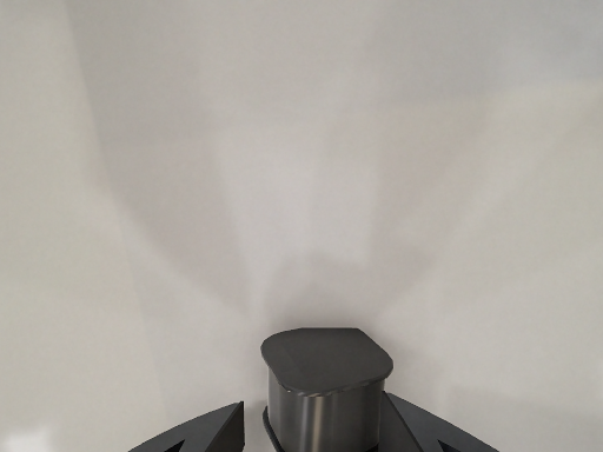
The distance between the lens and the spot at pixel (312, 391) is 8.9 centimeters.
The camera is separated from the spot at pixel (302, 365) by 9.8 centimeters.
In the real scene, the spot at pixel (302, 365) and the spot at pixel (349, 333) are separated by 1.9 centimeters, point to point.
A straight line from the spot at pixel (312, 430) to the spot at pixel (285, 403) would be 0.8 centimeters long.
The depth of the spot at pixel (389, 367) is 9.7 centimeters.
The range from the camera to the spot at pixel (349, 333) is 11.2 centimeters.
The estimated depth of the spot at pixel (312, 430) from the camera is 9.3 centimeters.
